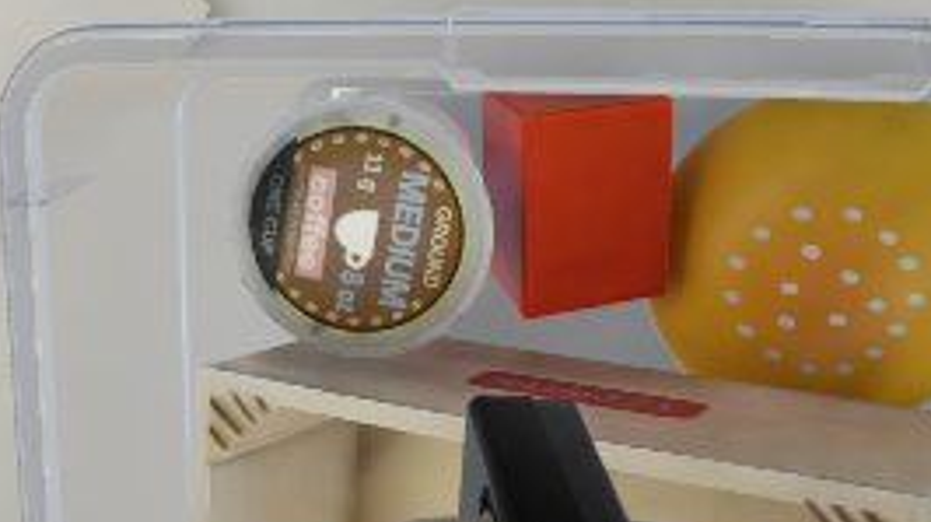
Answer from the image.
**will need to grip the coffee pod at (341, 211), how wide is it**
Around 51 mm

**depth from camera for the coffee pod at (341, 211)**
Around 277 mm

